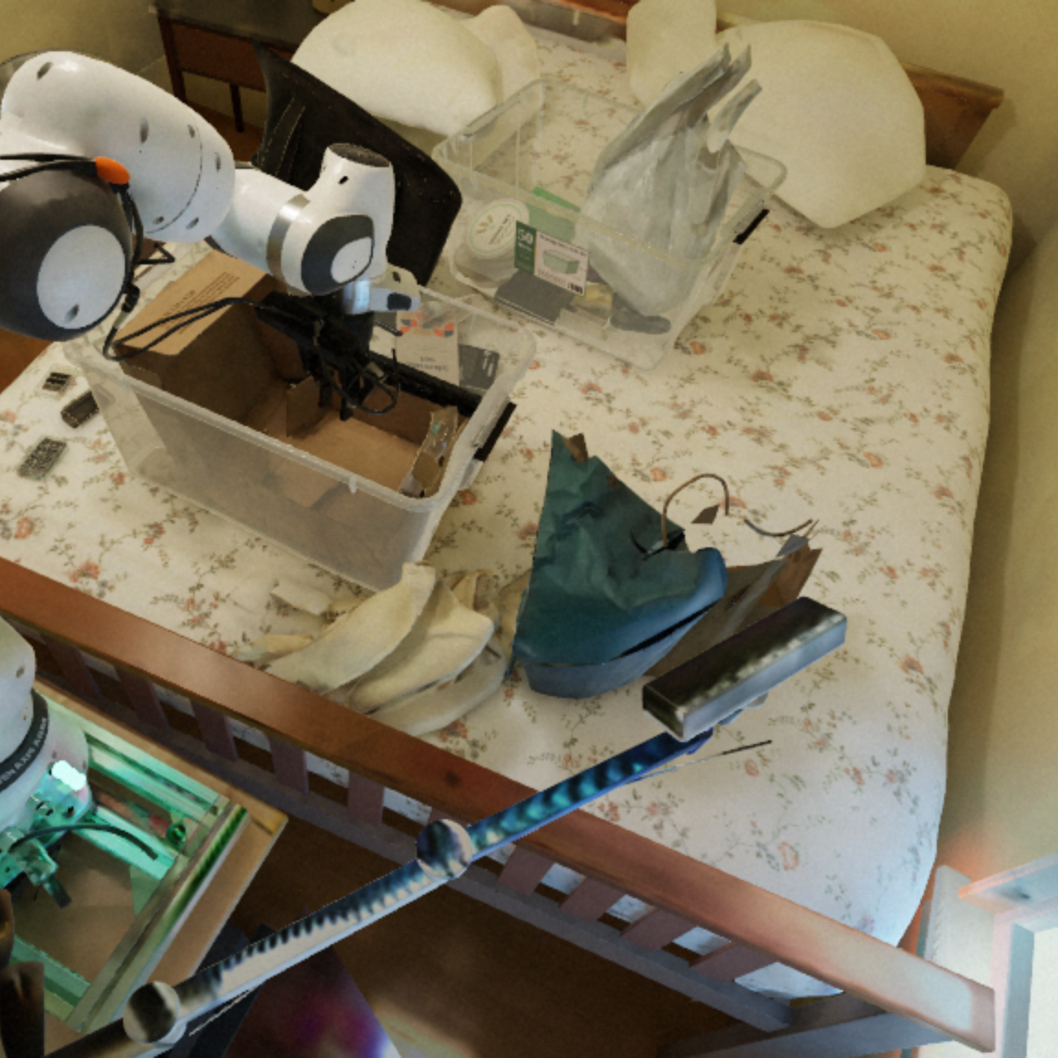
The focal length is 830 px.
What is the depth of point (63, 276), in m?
0.51
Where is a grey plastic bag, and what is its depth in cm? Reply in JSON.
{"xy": [689, 182], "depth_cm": 147.2}
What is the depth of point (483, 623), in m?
1.02
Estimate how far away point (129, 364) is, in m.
1.09
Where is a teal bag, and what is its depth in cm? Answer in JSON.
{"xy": [588, 529], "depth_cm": 100.9}
